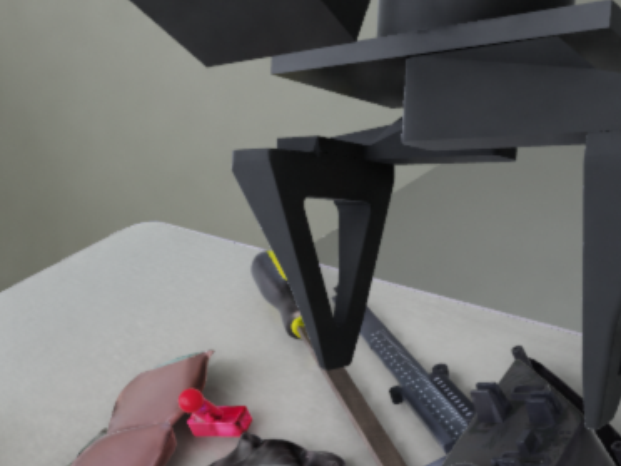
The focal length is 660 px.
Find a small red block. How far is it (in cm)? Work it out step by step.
Position in the image: (206, 415)
Opposite edges: (185, 412), (250, 414)
Apparent size = √((250 - 185)² + (414 - 412)²) = 65 px
Physical size ≈ 3.5 cm
Distance from the camera = focal length · physical size / apparent size = 660 · 3.5 / 65 = 35.5 cm
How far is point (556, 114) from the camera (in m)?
0.152
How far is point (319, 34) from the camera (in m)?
0.123
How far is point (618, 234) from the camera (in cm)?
15.0
